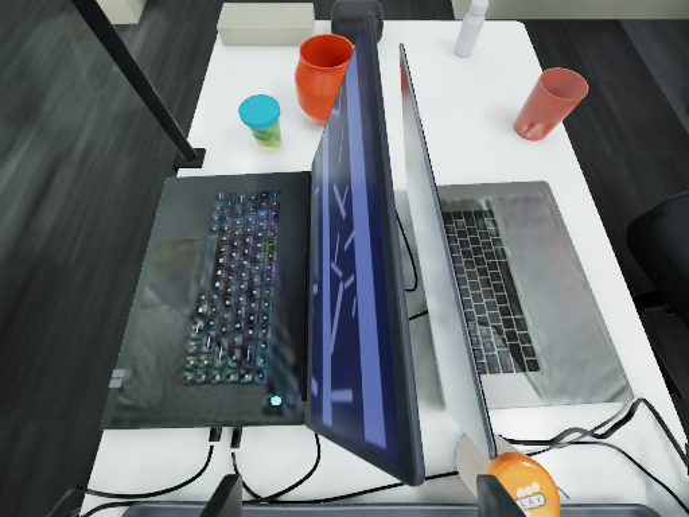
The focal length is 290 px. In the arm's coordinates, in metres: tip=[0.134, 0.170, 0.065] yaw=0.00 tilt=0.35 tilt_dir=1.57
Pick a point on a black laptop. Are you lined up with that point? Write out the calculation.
Black laptop: at (288, 298)
Going straight down, the gripper lands at: (351, 434)
Gap right in the picture: about -0.087 m
Gap up in the picture: about 0.147 m
Picture right, in the arm's axes = (cos(yaw), sin(yaw)) = (cos(0.00), sin(0.00)) = (1.000, 0.000)
Picture up, in the arm's axes = (-sin(yaw), cos(yaw)) = (0.000, 1.000)
Move = gap right * picture right + gap up * picture up = -0.087 * (1.000, 0.000) + 0.147 * (0.000, 1.000) = (-0.087, 0.147) m
Goal = tip + move = (0.134, 0.170) + (-0.087, 0.147) = (0.047, 0.317) m
Distance to move = sqrt((-0.087)^2 + 0.147^2) = 0.171 m
Lined up (within 0.02 m)? 0.171 >= 0.02, so no
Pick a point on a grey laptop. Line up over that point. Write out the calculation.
Grey laptop: at (481, 247)
Going straight down, the gripper lands at: (351, 434)
Gap right in the picture: about 0.217 m
Gap up in the picture: about 0.237 m
Picture right, in the arm's axes = (cos(yaw), sin(yaw)) = (cos(0.00), sin(0.00)) = (1.000, 0.000)
Picture up, in the arm's axes = (-sin(yaw), cos(yaw)) = (0.000, 1.000)
Move = gap right * picture right + gap up * picture up = 0.217 * (1.000, 0.000) + 0.237 * (0.000, 1.000) = (0.217, 0.237) m
Goal = tip + move = (0.134, 0.170) + (0.217, 0.237) = (0.351, 0.407) m
Distance to move = sqrt(0.217^2 + 0.237^2) = 0.321 m
Lined up already (within 0.02 m)? 0.321 >= 0.02, so no
